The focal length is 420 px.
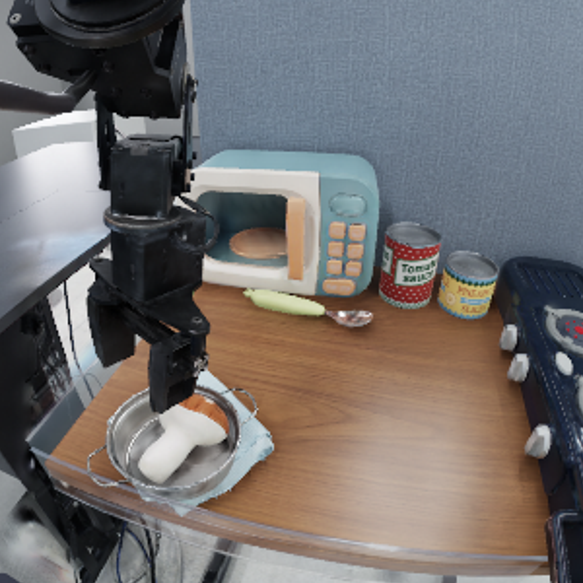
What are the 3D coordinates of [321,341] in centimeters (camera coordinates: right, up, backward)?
(3.2, -5.2, -43.9)

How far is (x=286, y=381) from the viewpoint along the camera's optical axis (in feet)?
1.269

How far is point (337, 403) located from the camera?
36.4cm

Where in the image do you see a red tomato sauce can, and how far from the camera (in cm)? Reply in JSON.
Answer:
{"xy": [411, 259], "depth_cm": 45.4}

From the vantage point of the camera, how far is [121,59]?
0.116 metres

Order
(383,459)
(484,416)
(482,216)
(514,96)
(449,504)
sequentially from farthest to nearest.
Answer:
(482,216) → (514,96) → (484,416) → (383,459) → (449,504)

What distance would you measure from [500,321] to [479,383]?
4.77 inches

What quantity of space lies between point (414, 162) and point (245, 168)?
0.705 feet

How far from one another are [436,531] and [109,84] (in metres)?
0.325

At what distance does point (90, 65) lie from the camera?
11.8 centimetres

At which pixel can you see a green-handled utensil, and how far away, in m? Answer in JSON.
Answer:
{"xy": [261, 296], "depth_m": 0.482}

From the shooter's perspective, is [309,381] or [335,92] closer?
[309,381]

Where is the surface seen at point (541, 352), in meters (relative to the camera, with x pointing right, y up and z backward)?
(0.237, -0.059, -0.348)

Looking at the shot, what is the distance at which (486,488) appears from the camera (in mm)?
280

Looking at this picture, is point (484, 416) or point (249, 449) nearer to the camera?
point (249, 449)

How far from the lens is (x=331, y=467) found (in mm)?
306

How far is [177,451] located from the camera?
27.7cm

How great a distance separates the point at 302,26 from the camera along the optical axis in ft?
1.433

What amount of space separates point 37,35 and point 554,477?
1.285ft
